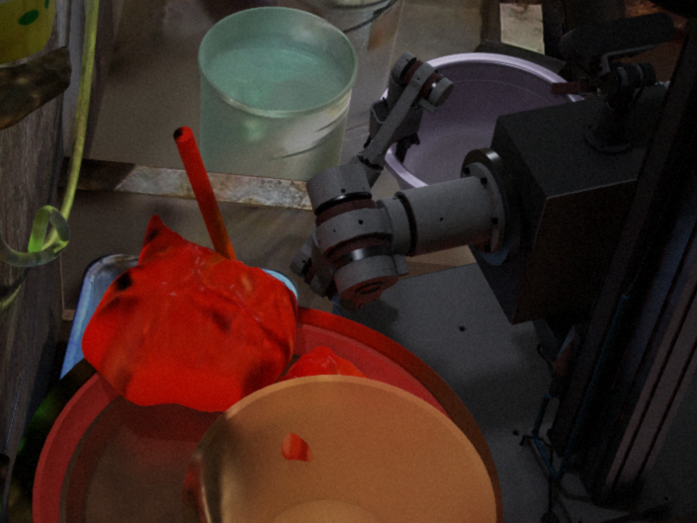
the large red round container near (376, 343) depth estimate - 2.05 meters
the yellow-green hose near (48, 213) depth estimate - 2.20 meters
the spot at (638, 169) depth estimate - 2.13 meters
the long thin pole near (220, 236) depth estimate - 2.05 meters
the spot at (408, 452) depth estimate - 1.89 meters
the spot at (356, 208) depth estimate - 2.09 meters
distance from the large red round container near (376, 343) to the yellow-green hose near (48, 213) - 0.52 meters
